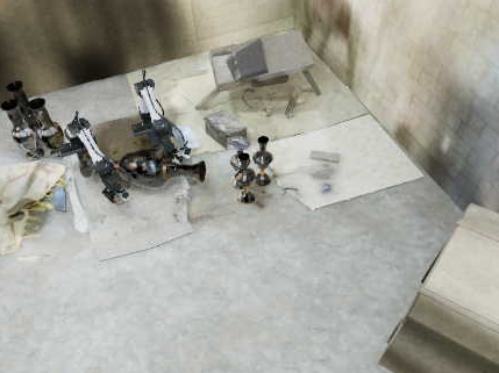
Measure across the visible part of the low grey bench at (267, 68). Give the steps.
True size ~ 61.6 cm
Edges: (214, 75), (314, 62)
Apparent size = sqrt((314 - 214)**2 + (75 - 62)**2) = 101 px
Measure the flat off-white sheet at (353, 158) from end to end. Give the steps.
True size ~ 76.9 cm
Edges: (275, 180), (397, 146)
Apparent size = sqrt((397 - 275)**2 + (180 - 146)**2) = 127 px
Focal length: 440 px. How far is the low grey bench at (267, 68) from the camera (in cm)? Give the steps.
Distance from the camera = focal length * true size / apparent size = 440 * 61.6 / 101 = 268.4 cm
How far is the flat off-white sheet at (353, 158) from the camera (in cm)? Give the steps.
Distance from the camera = focal length * true size / apparent size = 440 * 76.9 / 127 = 266.4 cm
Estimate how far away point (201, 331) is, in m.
2.012
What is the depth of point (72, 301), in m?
2.171
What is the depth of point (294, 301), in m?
2.059
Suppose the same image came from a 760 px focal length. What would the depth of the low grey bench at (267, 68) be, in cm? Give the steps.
Distance from the camera = focal length * true size / apparent size = 760 * 61.6 / 101 = 463.5 cm
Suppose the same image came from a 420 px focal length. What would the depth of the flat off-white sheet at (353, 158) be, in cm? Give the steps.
Distance from the camera = focal length * true size / apparent size = 420 * 76.9 / 127 = 254.3 cm
